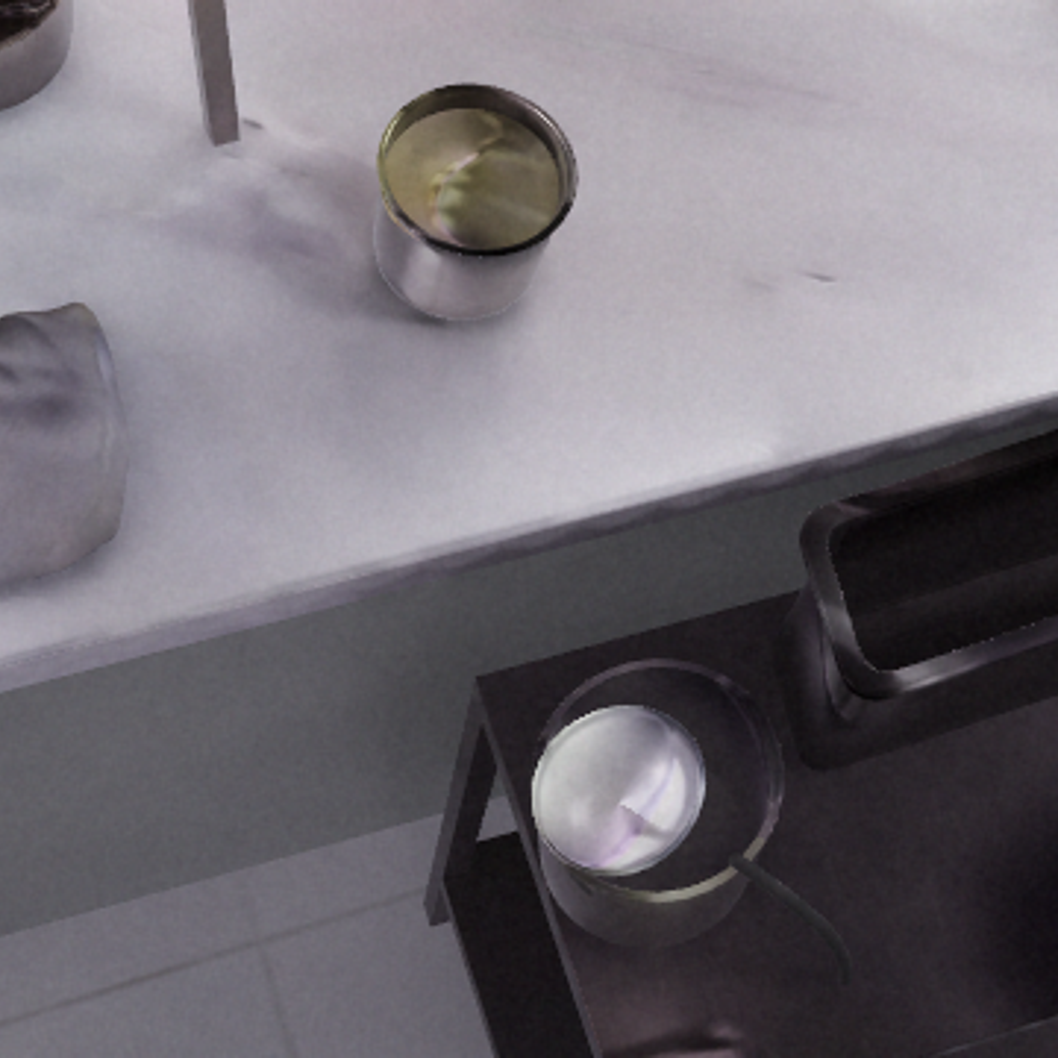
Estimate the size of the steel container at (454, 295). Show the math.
True size ≈ 15.3 cm
Edge pixels: (410, 305), (515, 94)
Size in pixels = √((515 - 410)² + (305 - 94)²) = 236 px
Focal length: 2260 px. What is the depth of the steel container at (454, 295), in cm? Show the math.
Distance = focal length × true size / size in pixels = 2260 × 15.3 / 236 = 146.5 cm
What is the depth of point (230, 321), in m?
1.503
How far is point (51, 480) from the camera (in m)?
1.403
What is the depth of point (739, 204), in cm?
156.2
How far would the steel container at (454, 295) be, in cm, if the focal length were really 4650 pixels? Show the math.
Distance = focal length × true size / size in pixels = 4650 × 15.3 / 236 = 301.5 cm
